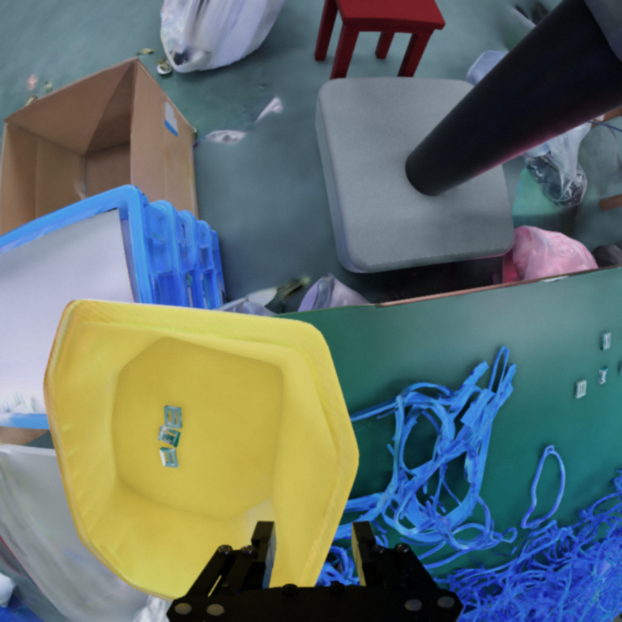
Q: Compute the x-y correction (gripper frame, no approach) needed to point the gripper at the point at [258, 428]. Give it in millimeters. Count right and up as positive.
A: [-47, +22]
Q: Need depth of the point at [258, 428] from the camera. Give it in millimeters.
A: 262
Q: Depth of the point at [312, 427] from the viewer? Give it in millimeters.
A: 190
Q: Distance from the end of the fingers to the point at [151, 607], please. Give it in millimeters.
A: 420
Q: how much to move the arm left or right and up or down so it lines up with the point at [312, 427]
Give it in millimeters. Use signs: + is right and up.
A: [-1, +43]
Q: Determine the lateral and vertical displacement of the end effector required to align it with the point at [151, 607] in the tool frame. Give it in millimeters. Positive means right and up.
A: [-232, -302]
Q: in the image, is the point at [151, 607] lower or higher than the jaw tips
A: lower
